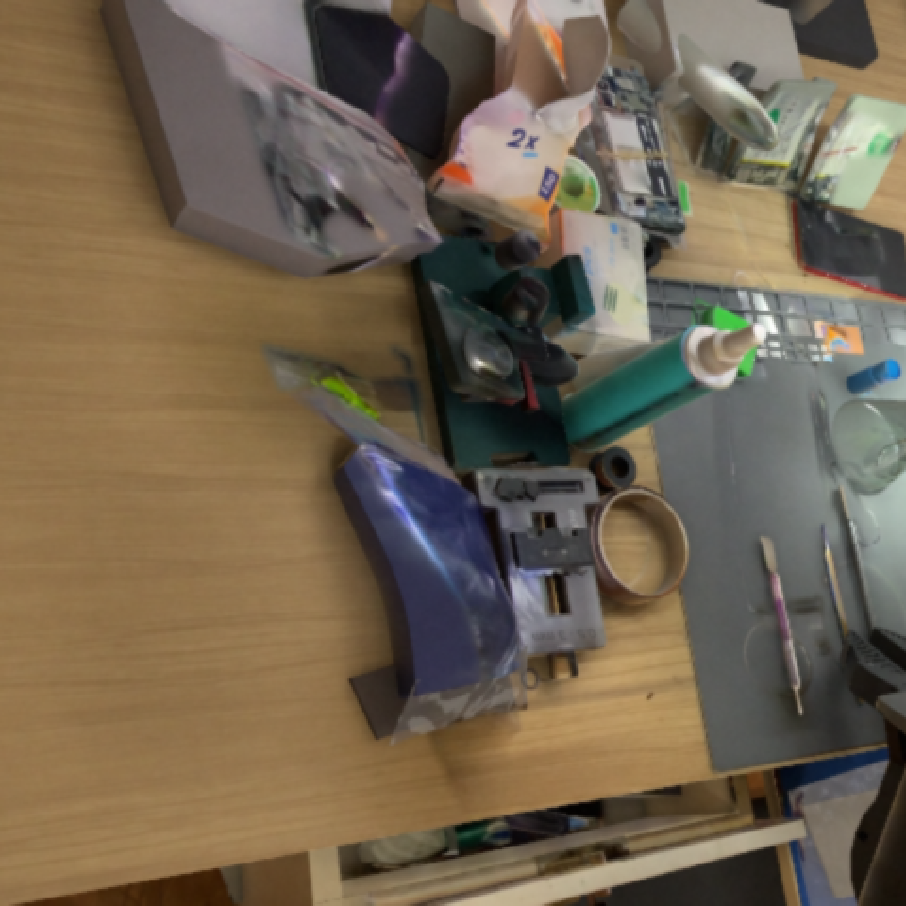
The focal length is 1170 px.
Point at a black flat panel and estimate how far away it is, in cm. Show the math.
Position in the image: (402, 67)
Opposite edges: (315, 26), (446, 115)
Apparent size = √((446 − 315)² + (115 − 26)²) = 158 px
Actual size ≈ 11.0 cm
Depth = focal length × actual size / apparent size = 1170 × 11.0 / 158 = 81.5 cm
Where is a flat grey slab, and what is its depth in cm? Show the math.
Position in the image: (318, 189)
Opposite edges: (126, 95), (421, 252)
Apparent size = √((421 − 126)² + (252 − 95)²) = 334 px
Actual size ≈ 21.4 cm
Depth = focal length × actual size / apparent size = 1170 × 21.4 / 334 = 75.0 cm
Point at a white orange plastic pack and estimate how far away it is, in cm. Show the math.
Position in the image: (512, 134)
Opposite edges: (487, 217), (585, 17)
Apparent size = √((585 − 487)² + (217 − 17)²) = 223 px
Actual size ≈ 15.9 cm
Depth = focal length × actual size / apparent size = 1170 × 15.9 / 223 = 83.4 cm
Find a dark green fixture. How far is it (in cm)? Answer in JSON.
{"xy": [486, 325], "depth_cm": 74.9}
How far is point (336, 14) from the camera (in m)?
0.834
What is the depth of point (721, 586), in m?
0.900
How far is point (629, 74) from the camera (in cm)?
97.9
